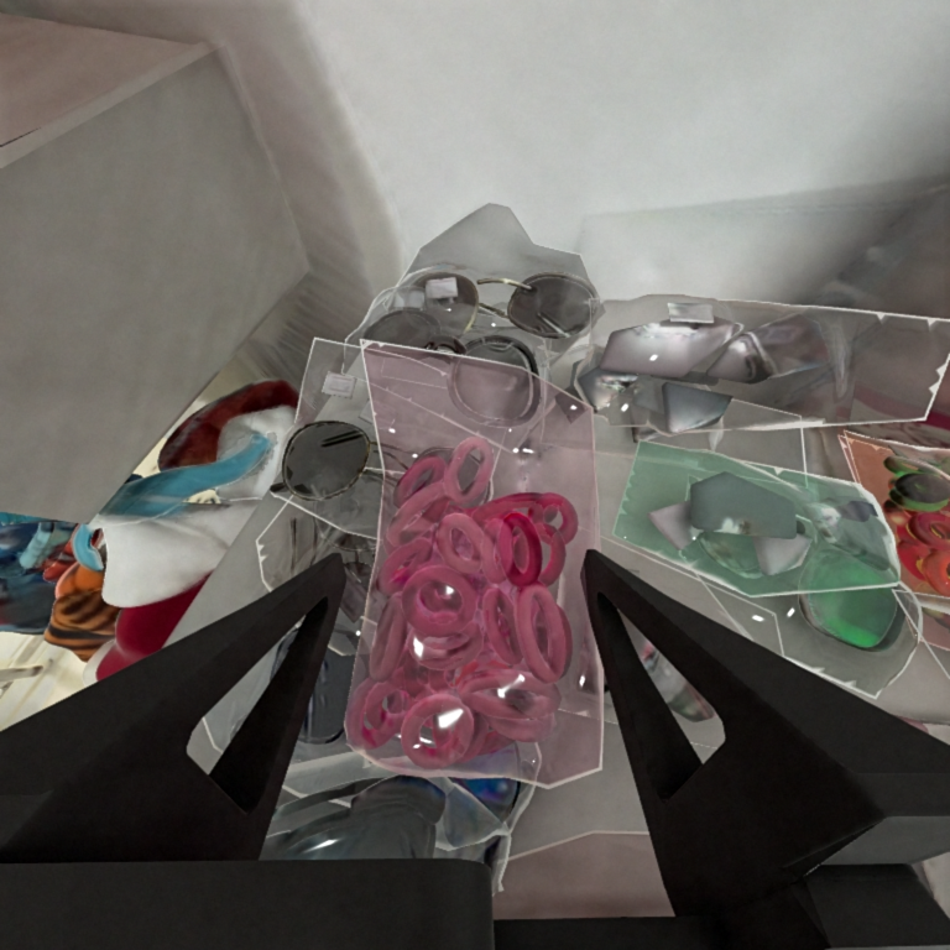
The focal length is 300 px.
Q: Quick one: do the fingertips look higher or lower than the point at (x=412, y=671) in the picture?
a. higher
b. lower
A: a
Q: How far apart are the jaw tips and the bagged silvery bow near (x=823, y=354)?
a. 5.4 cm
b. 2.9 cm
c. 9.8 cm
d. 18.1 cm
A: d
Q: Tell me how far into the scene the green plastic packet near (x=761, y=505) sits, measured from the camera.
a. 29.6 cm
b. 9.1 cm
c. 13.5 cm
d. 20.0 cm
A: c
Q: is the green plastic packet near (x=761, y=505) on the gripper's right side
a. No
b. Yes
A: b
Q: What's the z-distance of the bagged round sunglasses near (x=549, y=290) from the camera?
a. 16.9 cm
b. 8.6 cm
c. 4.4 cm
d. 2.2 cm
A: a
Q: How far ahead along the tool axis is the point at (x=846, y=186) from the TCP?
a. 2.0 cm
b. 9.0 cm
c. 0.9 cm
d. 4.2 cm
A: b
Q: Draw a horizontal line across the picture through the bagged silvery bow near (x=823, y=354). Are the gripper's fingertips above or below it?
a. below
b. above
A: a
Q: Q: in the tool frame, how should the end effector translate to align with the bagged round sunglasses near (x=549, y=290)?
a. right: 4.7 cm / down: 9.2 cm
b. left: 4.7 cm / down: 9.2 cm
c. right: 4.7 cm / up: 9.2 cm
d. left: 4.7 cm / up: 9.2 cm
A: c
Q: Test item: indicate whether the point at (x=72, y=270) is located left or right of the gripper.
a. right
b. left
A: b
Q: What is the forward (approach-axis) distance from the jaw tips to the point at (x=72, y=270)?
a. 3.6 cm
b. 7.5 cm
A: b
